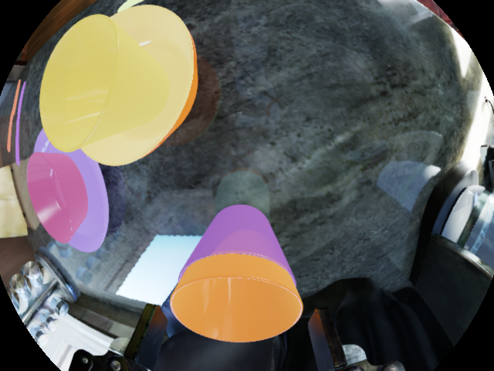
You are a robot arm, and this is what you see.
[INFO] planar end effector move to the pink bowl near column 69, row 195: 18.2cm left; 4.4cm up
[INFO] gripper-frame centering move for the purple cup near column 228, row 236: 0.5cm left; 3.3cm up
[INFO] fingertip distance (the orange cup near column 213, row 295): 4.2cm
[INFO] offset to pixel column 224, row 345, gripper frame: 2.1cm left; 13.9cm down; 1.9cm forward
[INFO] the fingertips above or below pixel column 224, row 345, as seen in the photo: above
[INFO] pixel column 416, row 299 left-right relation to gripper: right
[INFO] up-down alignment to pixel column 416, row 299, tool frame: 21.6cm down
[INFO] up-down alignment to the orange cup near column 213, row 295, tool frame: 2.8cm down
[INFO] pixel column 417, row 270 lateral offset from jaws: 31.8cm right
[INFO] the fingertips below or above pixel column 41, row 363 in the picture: above
